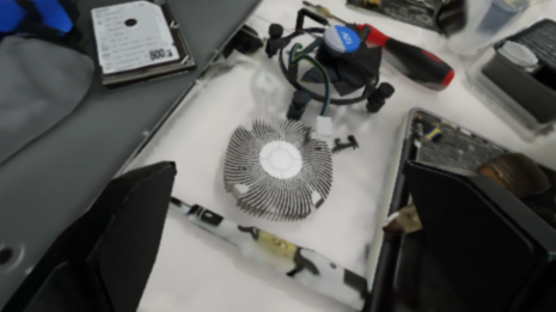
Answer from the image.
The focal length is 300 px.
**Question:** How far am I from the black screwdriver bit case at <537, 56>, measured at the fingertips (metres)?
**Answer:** 0.381 meters

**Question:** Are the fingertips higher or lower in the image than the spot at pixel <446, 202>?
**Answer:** Higher

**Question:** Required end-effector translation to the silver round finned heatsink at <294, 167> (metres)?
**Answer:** Right 0.013 meters; down 0.065 meters; forward 0.098 meters

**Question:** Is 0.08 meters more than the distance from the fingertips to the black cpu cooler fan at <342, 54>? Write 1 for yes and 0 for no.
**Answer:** 0

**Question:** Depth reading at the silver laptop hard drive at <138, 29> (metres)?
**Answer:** 0.247 meters

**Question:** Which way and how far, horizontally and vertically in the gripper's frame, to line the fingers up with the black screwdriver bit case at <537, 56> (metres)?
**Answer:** Right 0.290 meters; down 0.014 meters

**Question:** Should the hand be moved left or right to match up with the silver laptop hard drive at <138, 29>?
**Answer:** Left

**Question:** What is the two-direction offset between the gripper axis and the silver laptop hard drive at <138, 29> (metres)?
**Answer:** Left 0.115 meters; up 0.025 meters

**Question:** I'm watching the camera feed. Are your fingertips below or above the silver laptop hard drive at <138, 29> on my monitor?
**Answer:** Below

